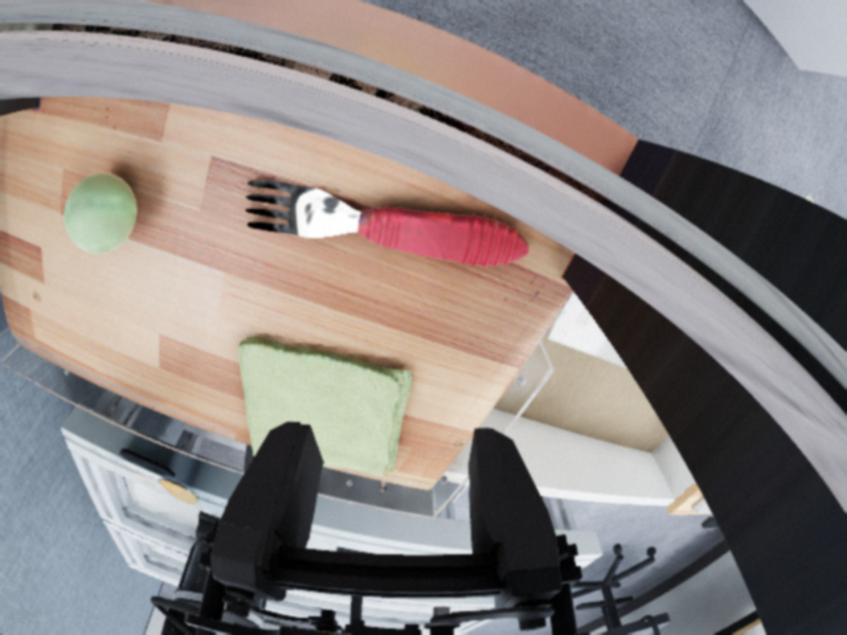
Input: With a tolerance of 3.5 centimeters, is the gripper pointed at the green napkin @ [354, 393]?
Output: Nope
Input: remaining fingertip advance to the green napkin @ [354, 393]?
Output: 8 centimeters
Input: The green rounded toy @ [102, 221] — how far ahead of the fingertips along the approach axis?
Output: 6 centimeters
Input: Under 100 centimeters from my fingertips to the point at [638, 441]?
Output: Yep
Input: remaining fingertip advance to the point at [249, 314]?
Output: 9 centimeters
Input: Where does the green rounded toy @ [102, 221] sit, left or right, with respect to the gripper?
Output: Left
